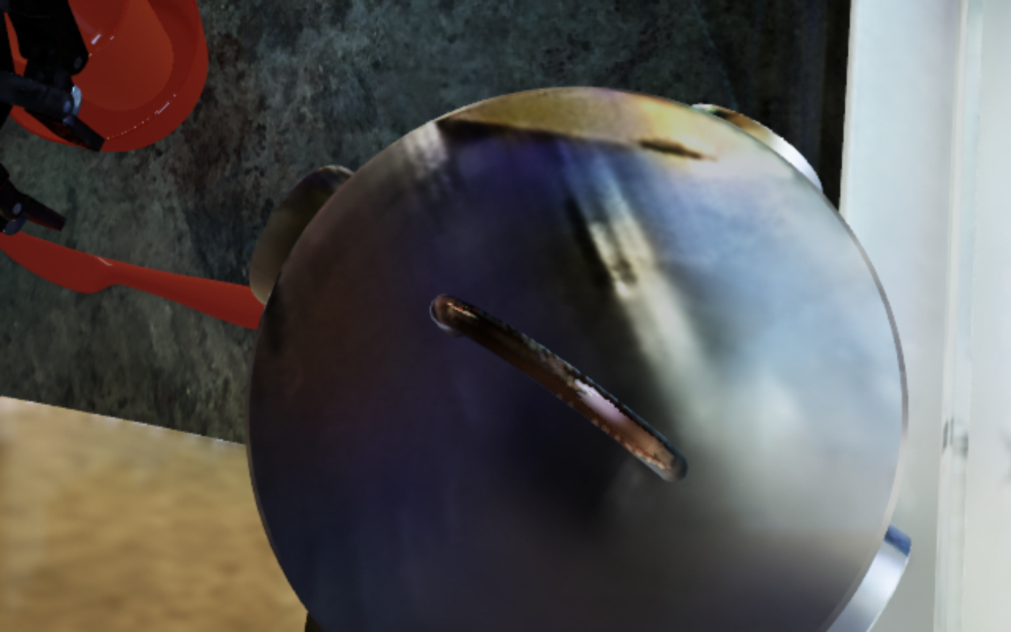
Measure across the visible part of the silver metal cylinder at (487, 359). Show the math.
Real size ≈ 16.1 cm
Endpoints: (249, 359), (903, 359)
Apparent size = 903 - 249 = 654 px
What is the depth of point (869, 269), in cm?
30.2
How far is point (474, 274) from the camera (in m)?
0.309
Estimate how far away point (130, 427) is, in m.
0.517
